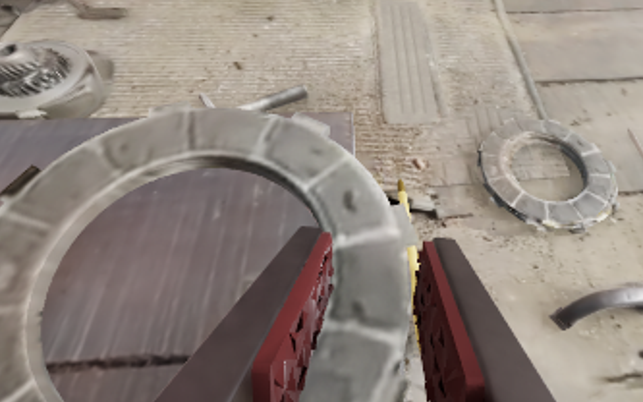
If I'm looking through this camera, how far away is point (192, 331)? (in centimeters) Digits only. 11.0
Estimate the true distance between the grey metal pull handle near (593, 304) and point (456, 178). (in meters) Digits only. 0.128
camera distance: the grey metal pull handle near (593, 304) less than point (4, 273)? No
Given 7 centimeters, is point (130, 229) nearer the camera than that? No
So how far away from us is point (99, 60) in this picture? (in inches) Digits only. 14.9
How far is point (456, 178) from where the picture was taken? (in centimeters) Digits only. 23.5
